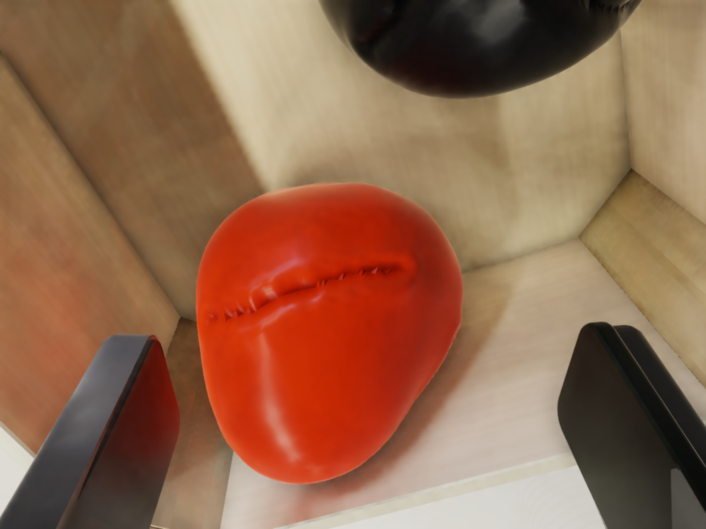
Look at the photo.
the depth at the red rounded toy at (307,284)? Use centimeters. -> It's 8.4 centimeters away.
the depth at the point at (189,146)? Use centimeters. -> It's 12.2 centimeters away.
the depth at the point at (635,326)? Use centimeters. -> It's 11.0 centimeters away.
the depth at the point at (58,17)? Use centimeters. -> It's 10.7 centimeters away.
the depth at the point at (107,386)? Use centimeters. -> It's 6.3 centimeters away.
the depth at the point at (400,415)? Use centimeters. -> It's 9.8 centimeters away.
